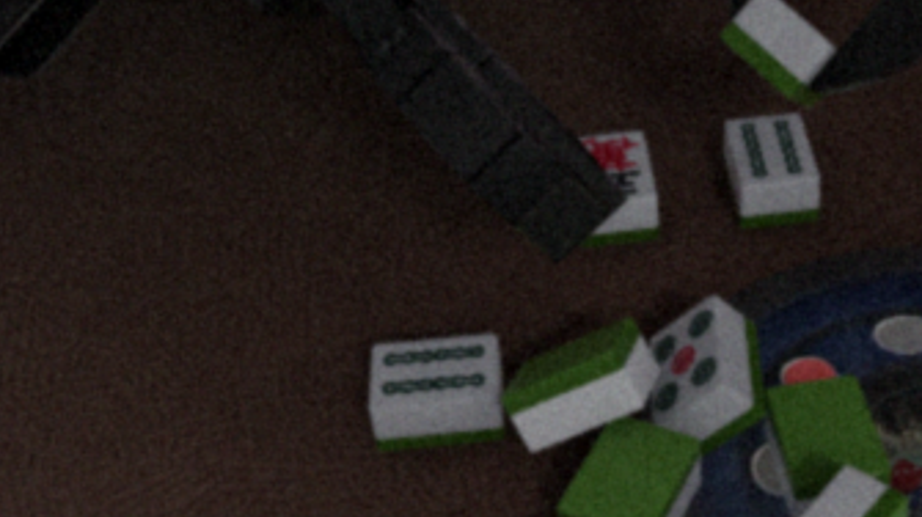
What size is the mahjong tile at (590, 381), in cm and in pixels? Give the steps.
Real span ≈ 5.9 cm
Endpoints: (509, 416), (651, 355)
Apparent span = √((651 - 509)² + (416 - 355)²) = 155 px
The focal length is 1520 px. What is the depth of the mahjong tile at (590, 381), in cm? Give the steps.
Distance = focal length × real span / apparent span = 1520 × 5.9 / 155 = 57.9 cm
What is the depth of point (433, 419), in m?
0.58
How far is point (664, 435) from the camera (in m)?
0.56
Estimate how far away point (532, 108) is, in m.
0.57
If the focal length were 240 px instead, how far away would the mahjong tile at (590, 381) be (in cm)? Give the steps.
Distance = focal length × real span / apparent span = 240 × 5.9 / 155 = 9.1 cm
